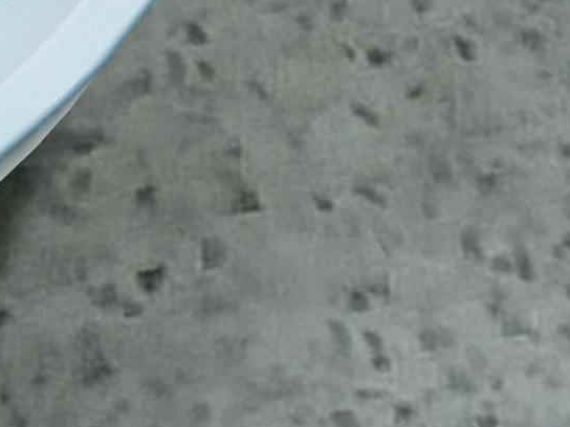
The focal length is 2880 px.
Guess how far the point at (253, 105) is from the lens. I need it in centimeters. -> 42.4
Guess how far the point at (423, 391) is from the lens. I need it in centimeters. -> 40.3
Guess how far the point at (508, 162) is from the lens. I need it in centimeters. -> 42.0
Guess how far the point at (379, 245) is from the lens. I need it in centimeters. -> 41.4
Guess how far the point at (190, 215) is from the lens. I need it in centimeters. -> 41.6
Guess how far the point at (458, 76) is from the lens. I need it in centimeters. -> 42.6
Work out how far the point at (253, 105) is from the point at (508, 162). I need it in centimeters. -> 3.8
